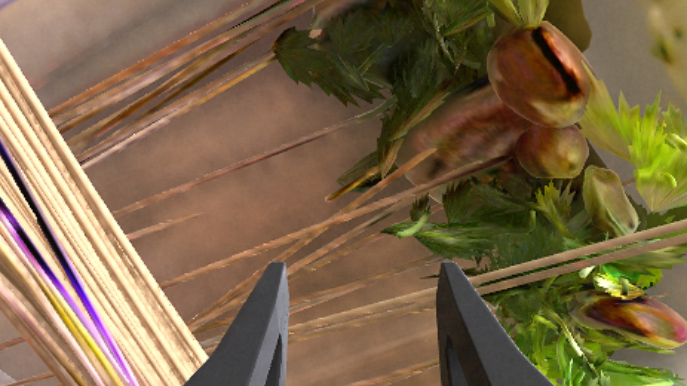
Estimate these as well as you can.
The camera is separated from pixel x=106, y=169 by 25 centimetres.
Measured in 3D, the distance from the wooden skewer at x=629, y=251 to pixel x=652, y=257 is 3 centimetres.
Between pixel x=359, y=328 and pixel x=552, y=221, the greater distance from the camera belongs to pixel x=359, y=328.
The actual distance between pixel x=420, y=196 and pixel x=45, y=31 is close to 15 centimetres.
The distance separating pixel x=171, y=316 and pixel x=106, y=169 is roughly 9 centimetres.
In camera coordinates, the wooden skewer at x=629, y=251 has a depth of 19 centimetres.
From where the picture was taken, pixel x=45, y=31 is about 20 centimetres away.
